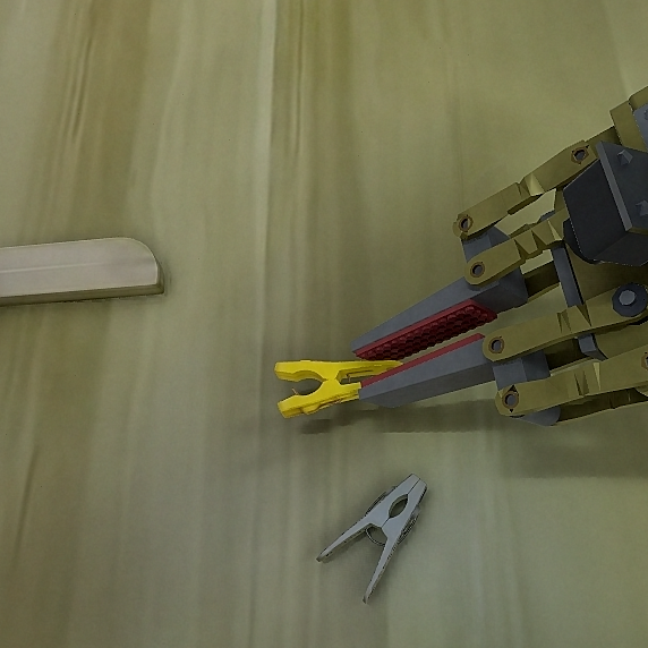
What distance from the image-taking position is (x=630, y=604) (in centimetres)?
25.2

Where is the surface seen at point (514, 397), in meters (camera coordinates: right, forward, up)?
(0.063, 0.210, -0.024)

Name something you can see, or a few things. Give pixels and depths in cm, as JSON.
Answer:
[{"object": "grey clip", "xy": [402, 491], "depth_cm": 26.9}, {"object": "wooden drying rack", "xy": [130, 272], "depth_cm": 33.2}, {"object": "yellow clothes clip", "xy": [320, 372], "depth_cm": 27.3}]

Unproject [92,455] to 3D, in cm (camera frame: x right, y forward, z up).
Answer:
(-11.2, 30.6, -6.4)

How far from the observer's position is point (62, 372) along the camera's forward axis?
32.7 centimetres

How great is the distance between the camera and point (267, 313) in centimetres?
32.6

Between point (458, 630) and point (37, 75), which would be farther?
point (37, 75)

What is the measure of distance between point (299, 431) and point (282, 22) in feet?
0.856

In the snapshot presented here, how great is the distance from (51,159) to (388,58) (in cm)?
20.7

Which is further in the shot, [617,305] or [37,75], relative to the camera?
[37,75]

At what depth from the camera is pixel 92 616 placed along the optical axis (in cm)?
27.6

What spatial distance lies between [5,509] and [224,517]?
0.353ft

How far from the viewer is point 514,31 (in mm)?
380

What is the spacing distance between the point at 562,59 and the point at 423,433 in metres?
0.231

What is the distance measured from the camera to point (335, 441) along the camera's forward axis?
11.58 inches

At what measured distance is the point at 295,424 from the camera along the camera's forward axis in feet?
0.984

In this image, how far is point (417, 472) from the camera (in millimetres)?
284

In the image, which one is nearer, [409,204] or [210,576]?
[210,576]
